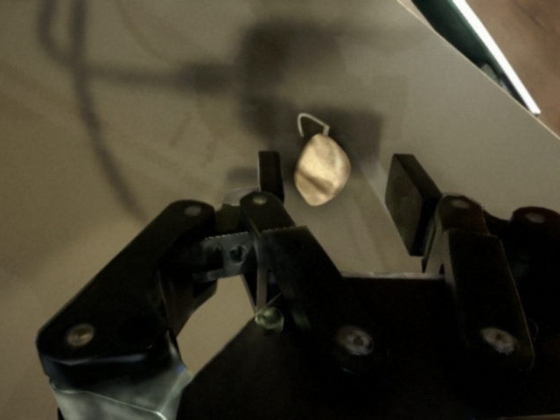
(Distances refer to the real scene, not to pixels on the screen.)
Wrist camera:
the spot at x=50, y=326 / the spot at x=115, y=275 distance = 1.7 cm.
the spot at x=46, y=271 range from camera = 20.9 cm.
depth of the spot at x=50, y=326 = 7.9 cm.
